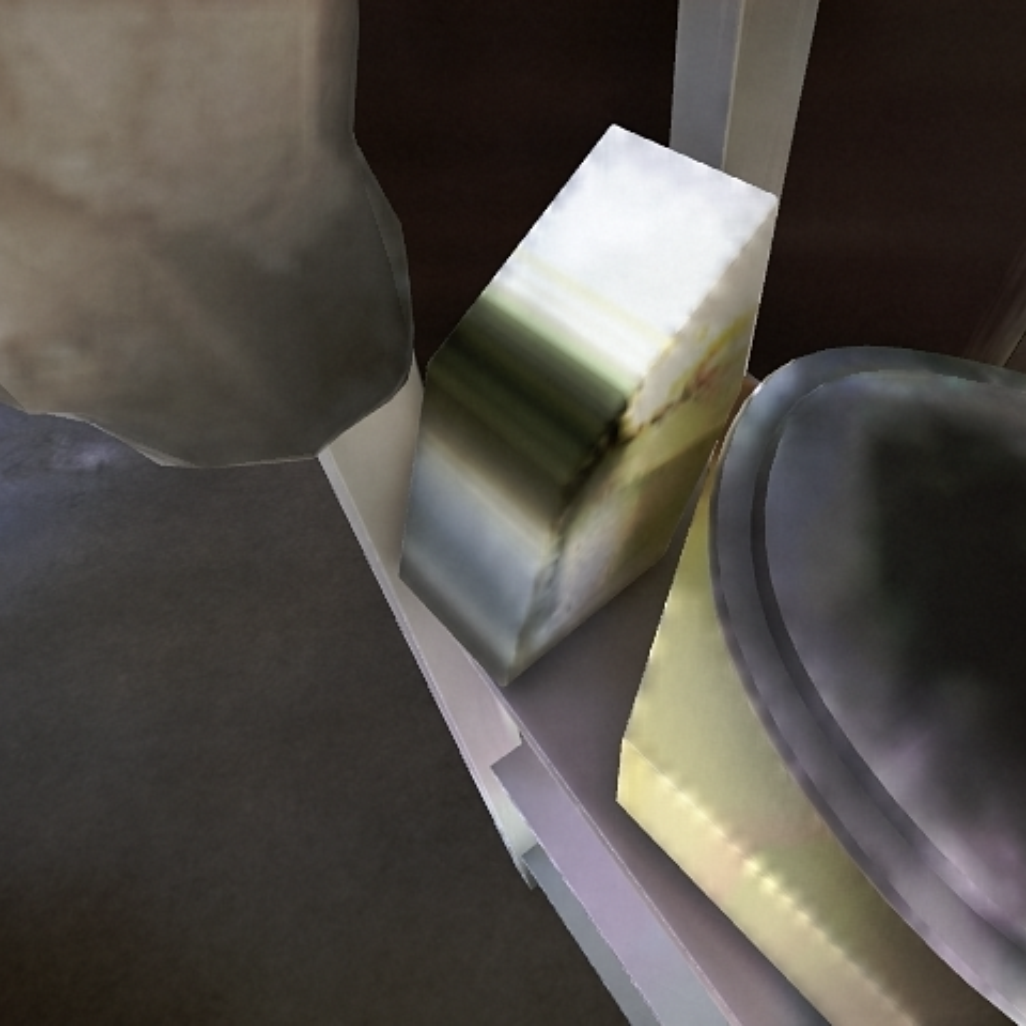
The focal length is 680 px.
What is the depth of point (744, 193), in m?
0.171
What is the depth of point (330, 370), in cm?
9.7
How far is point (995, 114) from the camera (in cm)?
35.3
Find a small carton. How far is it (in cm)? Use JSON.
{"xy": [535, 434], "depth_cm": 17.4}
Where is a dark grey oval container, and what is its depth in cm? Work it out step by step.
Position in the image: (1003, 599)
Edge pixels: (976, 361), (976, 989)
Size in pixels = 989 - 361 = 628 px
Physical size ≈ 11.1 cm
Depth = focal length × physical size / size in pixels = 680 × 11.1 / 628 = 12.0 cm
